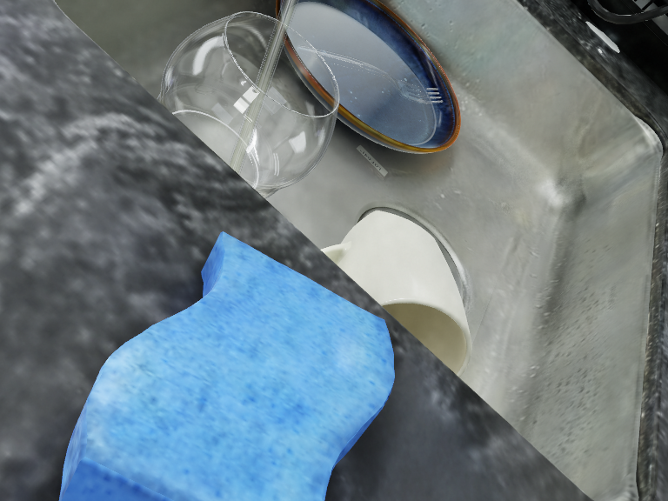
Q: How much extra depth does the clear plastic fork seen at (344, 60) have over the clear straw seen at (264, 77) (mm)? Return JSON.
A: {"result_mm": 187}
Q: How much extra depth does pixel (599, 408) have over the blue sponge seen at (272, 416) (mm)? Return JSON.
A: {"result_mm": 266}
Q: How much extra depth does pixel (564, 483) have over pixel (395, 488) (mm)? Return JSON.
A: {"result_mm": 61}
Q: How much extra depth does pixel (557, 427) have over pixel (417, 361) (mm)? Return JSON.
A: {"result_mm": 173}
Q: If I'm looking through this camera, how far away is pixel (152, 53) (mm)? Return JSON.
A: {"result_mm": 570}
